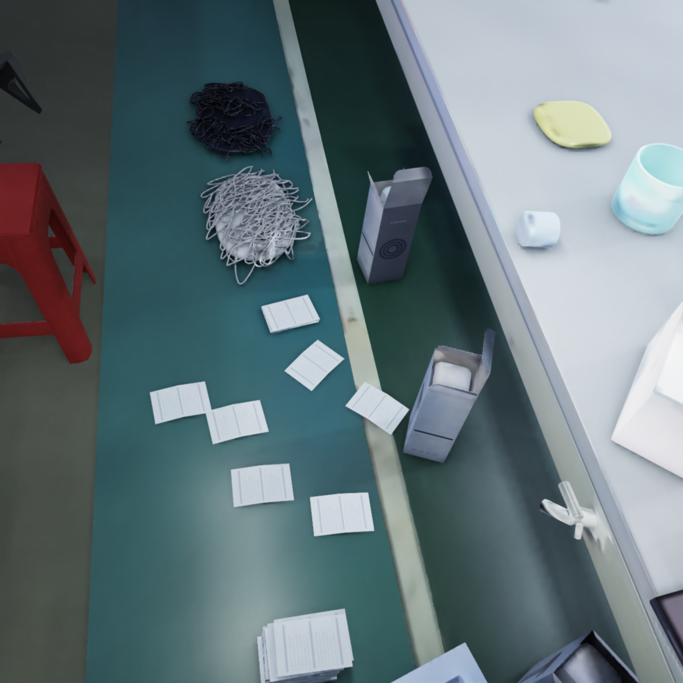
does the box seen at (432, 419) exceed 200 cm in distance from the camera
(yes/no)
No.

Depth estimate for the white printed paper seen at (317, 634), please.
Around 76.7 cm.

how far between the turquoise cup seen at (653, 207) and the box seen at (432, 419)
Around 42.1 cm.

What distance is the turquoise cup seen at (653, 207) from the camera at?
Around 59.9 cm.

How far into the scene is the point at (519, 404), counting from the camera?
Around 108.2 cm.

Give me the range from the camera to the white leaflet seen at (277, 477).
Around 95.7 cm.

Depth to the point at (137, 34), please.
Around 160.1 cm.

